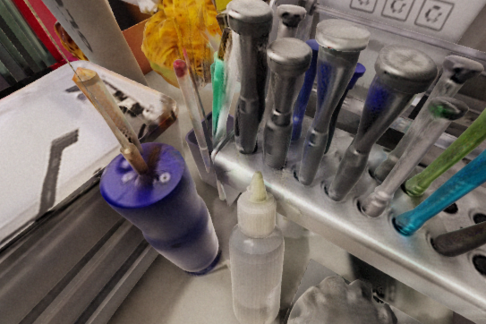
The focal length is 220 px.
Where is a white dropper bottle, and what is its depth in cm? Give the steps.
Position in the image: (265, 251)
Endpoints: (230, 257), (283, 257)
Size in the image = 283 − 230 = 53 px
Real size ≈ 3.3 cm
Distance from the camera = focal length × real size / size in the image = 220 × 3.3 / 53 = 13.7 cm
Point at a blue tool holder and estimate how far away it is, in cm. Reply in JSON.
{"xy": [177, 219], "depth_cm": 11.3}
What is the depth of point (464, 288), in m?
0.111
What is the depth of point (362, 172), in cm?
10.6
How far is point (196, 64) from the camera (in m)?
0.216
